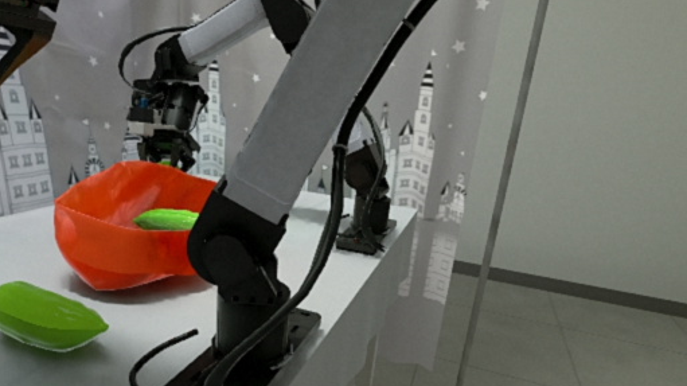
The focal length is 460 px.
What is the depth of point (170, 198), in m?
0.766
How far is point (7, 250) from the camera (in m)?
0.631
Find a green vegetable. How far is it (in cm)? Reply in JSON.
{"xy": [7, 303], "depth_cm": 40.5}
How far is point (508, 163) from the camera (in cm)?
111.2
